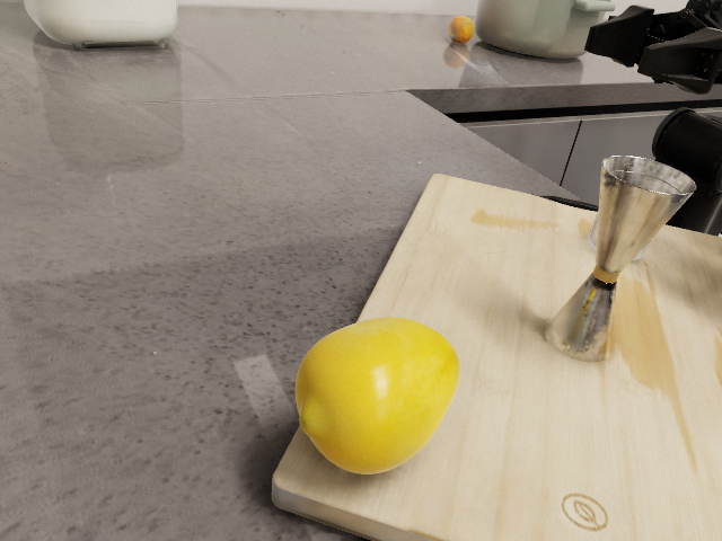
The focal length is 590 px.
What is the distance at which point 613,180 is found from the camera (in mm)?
296

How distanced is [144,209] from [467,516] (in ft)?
1.17

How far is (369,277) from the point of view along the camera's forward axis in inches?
17.04

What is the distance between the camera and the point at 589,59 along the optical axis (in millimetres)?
1180

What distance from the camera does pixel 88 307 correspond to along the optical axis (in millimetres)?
370

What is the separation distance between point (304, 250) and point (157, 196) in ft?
0.48

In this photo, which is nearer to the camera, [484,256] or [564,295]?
[564,295]

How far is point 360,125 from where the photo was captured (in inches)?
27.74

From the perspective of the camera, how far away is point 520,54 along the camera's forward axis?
112.9 centimetres

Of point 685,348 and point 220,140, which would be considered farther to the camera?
point 220,140

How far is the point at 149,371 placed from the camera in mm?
330

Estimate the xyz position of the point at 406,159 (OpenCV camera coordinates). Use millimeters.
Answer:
(49, -120, 632)

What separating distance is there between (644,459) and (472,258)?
0.18m

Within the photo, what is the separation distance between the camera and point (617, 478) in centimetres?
28.0

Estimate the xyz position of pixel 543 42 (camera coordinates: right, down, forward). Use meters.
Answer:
(0.338, -0.424, 1.087)

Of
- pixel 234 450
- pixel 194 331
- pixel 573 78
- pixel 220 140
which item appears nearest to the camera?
pixel 234 450

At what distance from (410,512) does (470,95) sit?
771 mm
